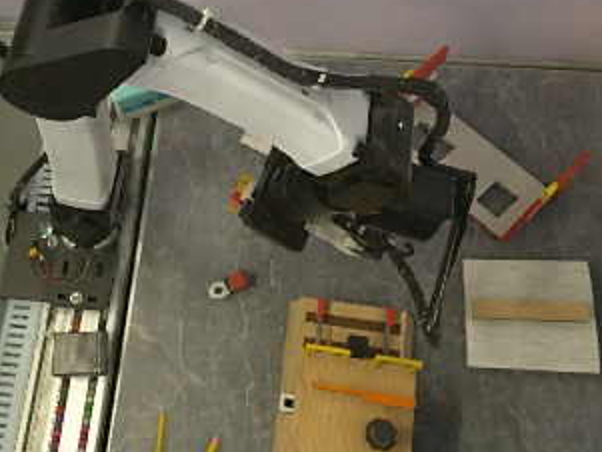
[request] the depth at the small black box seen at (69, 355)? Give it in cm. Roughly is fine. Reply in plain English.
[reply] That's 75 centimeters.
[request] Depth of the spot at pixel (373, 319) minus depth of the spot at pixel (235, 33)? Give it in cm. Roughly is fine. Reply in plain English.
[reply] Roughly 33 centimeters farther from the camera.
[request] Work out how far the spot at pixel (75, 127) is from the camera's viewpoint. Give it in cm. Roughly is fine. Reply in plain English.
[reply] Roughly 53 centimeters from the viewpoint.
[request] what's the real distance the spot at pixel (541, 289) to the small black box seen at (69, 355)
Give it in cm. Roughly is fine. Reply in plain English.
[reply] Approximately 51 centimeters.
[request] Camera-to-spot at pixel (553, 211) range? Give it in cm. Roughly is fine. Reply in plain English.
[reply] 88 centimeters from the camera.
[request] Give me the depth of the spot at pixel (591, 401). Give it in cm. Roughly is fine. Reply in plain English.
[reply] Depth: 80 centimeters.
[request] Looking at this photo, what's the depth of the spot at pixel (541, 289)? Give it in cm. Roughly is fine. Reply in plain English.
[reply] The spot at pixel (541, 289) sits about 81 centimeters away.
